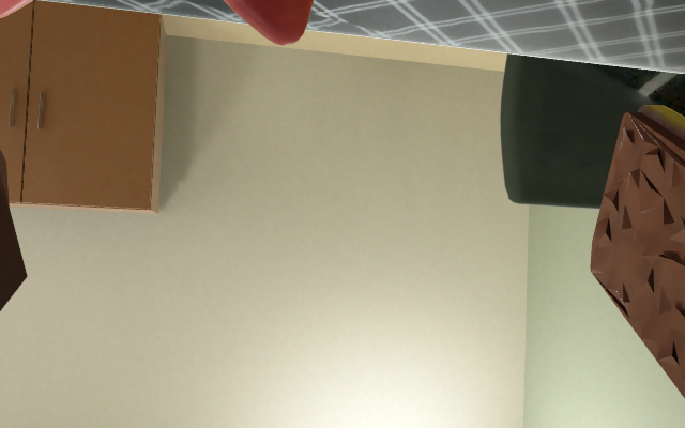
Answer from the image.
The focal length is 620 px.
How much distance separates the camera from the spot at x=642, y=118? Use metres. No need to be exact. 0.08
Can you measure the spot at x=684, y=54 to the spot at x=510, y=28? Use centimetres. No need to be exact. 18
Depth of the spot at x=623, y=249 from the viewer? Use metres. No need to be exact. 0.08
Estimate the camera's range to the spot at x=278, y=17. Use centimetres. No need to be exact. 11
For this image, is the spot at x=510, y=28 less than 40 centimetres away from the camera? Nope
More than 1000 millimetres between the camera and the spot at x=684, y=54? Nope
